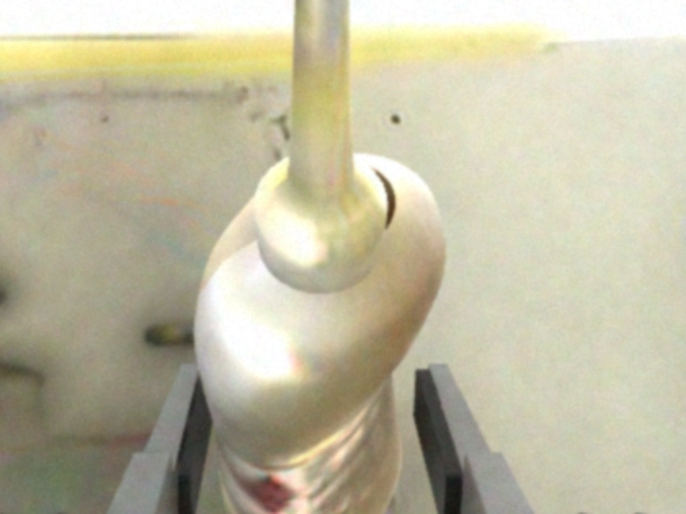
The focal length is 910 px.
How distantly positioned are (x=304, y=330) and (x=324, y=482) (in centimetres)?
5.1

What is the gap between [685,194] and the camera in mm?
316

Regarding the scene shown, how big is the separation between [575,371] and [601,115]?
0.344 feet

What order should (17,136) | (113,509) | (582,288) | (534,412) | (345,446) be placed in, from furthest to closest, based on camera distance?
1. (17,136)
2. (582,288)
3. (534,412)
4. (345,446)
5. (113,509)

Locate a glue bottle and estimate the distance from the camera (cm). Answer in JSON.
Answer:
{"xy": [334, 487], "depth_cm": 19.2}

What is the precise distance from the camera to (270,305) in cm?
14.9

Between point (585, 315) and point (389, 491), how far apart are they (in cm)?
9.8

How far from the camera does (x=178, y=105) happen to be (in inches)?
12.95

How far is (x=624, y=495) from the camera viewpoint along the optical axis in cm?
25.8

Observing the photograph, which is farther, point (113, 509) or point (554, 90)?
point (554, 90)

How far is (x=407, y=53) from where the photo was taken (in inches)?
13.67

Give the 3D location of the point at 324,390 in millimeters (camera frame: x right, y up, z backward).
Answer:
(-3, -23, -154)

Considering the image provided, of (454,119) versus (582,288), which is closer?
(582,288)

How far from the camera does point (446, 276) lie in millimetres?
295

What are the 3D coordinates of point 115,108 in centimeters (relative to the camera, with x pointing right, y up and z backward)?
(-8.3, 5.4, -32.7)

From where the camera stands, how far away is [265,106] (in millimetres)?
330

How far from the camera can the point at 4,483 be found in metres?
0.25

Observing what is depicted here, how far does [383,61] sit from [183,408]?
0.20 metres
